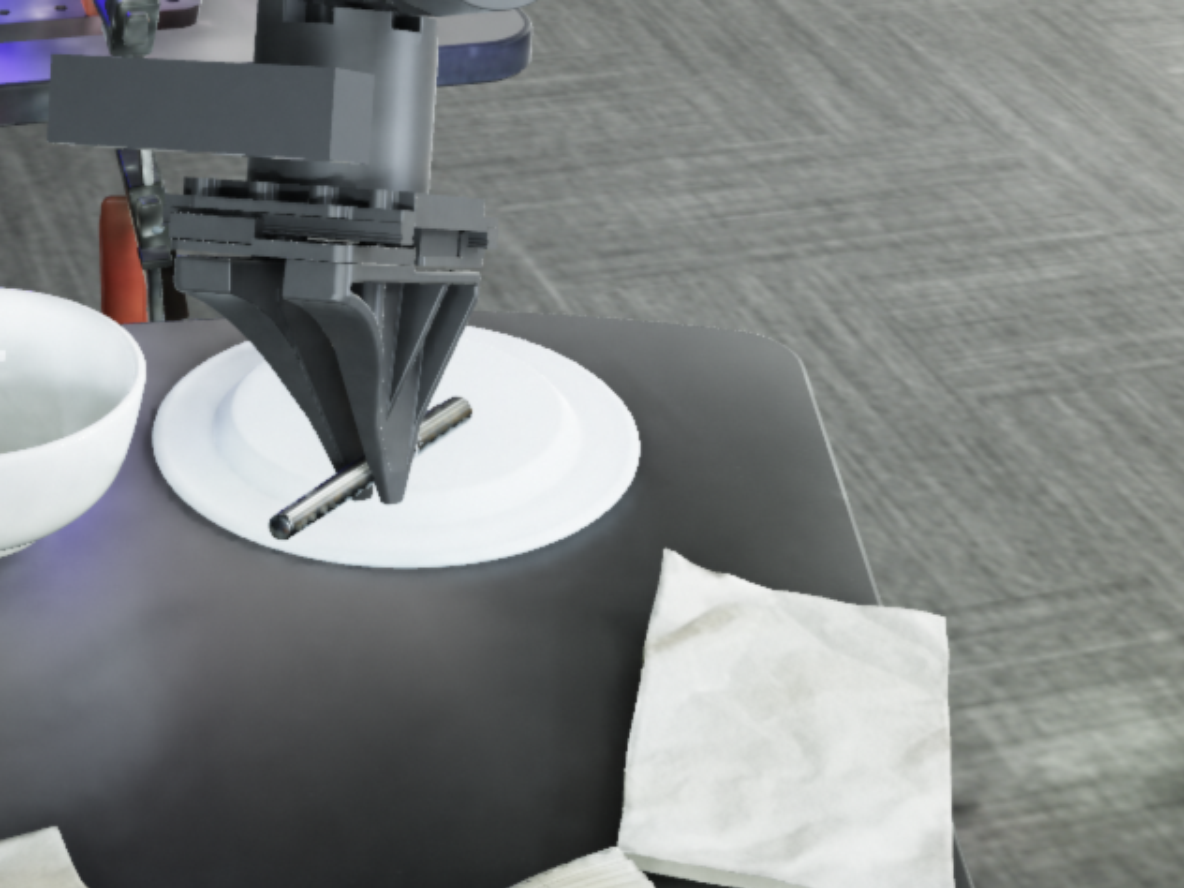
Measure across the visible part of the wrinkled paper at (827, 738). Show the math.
Physical span ~ 10.7 cm
Edge pixels: (635, 708), (949, 758)
Span in pixels = sqrt((949 - 635)**2 + (758 - 708)**2) = 318 px
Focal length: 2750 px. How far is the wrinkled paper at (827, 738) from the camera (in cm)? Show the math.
Distance from the camera = focal length * physical span / span in pixels = 2750 * 10.7 / 318 = 92.5 cm
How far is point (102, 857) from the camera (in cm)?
86.1
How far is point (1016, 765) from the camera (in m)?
2.101
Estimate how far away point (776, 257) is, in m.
2.830
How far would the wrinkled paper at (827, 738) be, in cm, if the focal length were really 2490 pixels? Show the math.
Distance from the camera = focal length * physical span / span in pixels = 2490 * 10.7 / 318 = 83.8 cm
